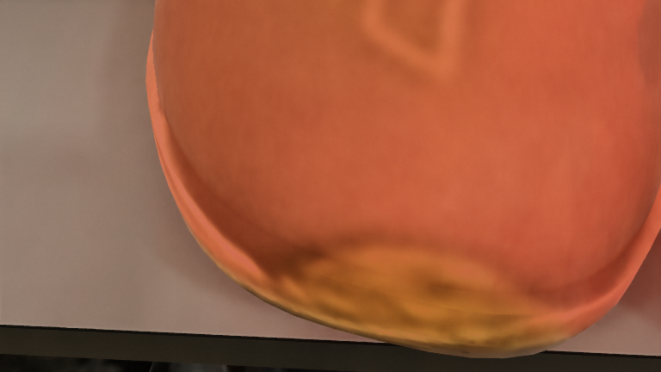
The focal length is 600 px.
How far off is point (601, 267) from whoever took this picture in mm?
75 mm
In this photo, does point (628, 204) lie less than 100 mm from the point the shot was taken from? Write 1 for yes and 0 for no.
1
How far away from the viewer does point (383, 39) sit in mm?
70 mm
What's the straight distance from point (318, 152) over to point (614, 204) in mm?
36 mm
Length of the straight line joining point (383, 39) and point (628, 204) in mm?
37 mm
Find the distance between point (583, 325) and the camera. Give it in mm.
82 mm
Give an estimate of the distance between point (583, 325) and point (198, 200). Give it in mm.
56 mm
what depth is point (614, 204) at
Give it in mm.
71 mm
